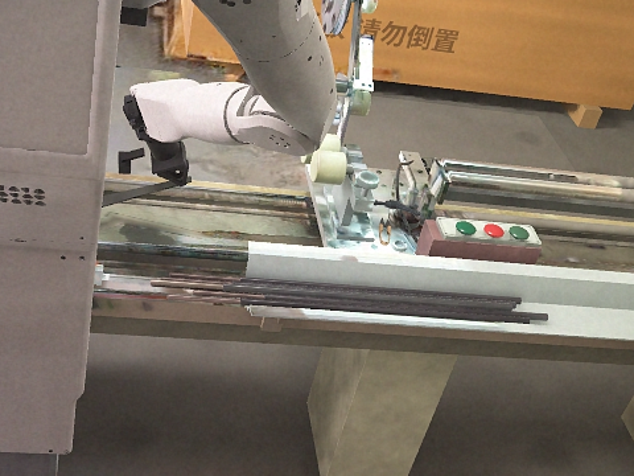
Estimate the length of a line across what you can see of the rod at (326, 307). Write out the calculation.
Physical span ≈ 71.6 cm
Edge pixels: (167, 296), (529, 321)
Span in pixels = sqrt((529 - 167)^2 + (321 - 296)^2) = 363 px
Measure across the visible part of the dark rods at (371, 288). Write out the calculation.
Physical span ≈ 71.8 cm
Edge pixels: (169, 274), (521, 300)
Span in pixels = sqrt((521 - 169)^2 + (300 - 274)^2) = 353 px
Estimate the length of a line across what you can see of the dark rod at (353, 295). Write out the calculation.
Physical span ≈ 71.6 cm
Edge pixels: (150, 281), (512, 307)
Span in pixels = sqrt((512 - 150)^2 + (307 - 281)^2) = 363 px
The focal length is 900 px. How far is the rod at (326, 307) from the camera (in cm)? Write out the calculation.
Depth = focal length * physical span / span in pixels = 900 * 71.6 / 363 = 177.5 cm
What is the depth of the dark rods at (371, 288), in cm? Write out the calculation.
Depth = focal length * physical span / span in pixels = 900 * 71.8 / 353 = 183.1 cm
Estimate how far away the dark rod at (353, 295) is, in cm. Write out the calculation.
Depth = focal length * physical span / span in pixels = 900 * 71.6 / 363 = 177.5 cm
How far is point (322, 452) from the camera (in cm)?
237.1
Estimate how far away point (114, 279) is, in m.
1.797
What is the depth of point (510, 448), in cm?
259.6
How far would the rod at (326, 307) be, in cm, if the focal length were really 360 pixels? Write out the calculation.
Depth = focal length * physical span / span in pixels = 360 * 71.6 / 363 = 71.0 cm
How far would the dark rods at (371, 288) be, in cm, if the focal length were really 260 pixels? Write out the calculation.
Depth = focal length * physical span / span in pixels = 260 * 71.8 / 353 = 52.9 cm
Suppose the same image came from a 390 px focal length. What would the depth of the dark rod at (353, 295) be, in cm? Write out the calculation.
Depth = focal length * physical span / span in pixels = 390 * 71.6 / 363 = 76.9 cm
